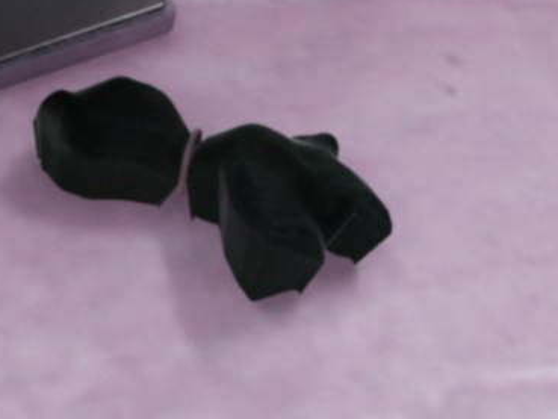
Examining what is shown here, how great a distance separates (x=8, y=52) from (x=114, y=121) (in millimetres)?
70

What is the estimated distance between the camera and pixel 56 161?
0.54 meters

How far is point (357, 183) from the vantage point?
537mm

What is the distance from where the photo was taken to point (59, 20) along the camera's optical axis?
1.902 ft

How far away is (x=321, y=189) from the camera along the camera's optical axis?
52.7cm

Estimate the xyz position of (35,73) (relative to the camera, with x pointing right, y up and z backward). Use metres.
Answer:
(-0.104, 0.058, -0.576)

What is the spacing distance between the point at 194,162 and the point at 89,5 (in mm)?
103

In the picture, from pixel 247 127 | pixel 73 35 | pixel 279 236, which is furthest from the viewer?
pixel 73 35

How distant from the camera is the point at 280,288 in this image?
52.9 cm

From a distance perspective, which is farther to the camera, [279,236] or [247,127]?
[247,127]

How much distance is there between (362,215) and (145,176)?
0.09m

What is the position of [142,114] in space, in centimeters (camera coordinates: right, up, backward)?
(-5.3, 3.7, -52.9)

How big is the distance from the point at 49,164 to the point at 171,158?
51mm

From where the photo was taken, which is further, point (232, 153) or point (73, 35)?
point (73, 35)

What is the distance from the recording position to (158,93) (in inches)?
21.09

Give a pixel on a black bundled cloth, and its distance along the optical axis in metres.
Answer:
[297,209], 0.513 metres

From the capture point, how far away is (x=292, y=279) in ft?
1.72

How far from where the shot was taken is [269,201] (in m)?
0.51
